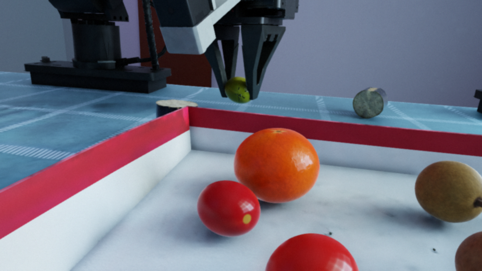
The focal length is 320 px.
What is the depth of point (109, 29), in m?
0.435
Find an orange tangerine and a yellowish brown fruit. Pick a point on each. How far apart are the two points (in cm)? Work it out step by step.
Orange tangerine: at (283, 158), depth ~ 14.4 cm
Yellowish brown fruit: at (446, 189), depth ~ 13.9 cm
Offset across the image ~ 7.2 cm
Depth offset = 14.4 - 13.9 = 0.5 cm
Straight-line distance = sqrt(offset across the image**2 + depth offset**2) = sqrt(7.2**2 + 0.5**2) = 7.2 cm
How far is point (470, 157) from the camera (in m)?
0.199
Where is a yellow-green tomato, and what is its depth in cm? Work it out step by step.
Location: (238, 93)
Edges: (233, 77), (240, 103)
Apparent span = sqrt((240 - 233)**2 + (103 - 77)**2) = 27 px
Physical span ~ 2.8 cm
Distance = focal length * physical span / apparent span = 320 * 2.8 / 27 = 33.2 cm
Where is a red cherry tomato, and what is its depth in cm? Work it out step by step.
Location: (220, 216)
Edges: (206, 186), (250, 230)
Apparent span = sqrt((250 - 206)**2 + (230 - 186)**2) = 62 px
Physical span ~ 2.5 cm
Distance = focal length * physical span / apparent span = 320 * 2.5 / 62 = 12.9 cm
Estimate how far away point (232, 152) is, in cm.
22.7
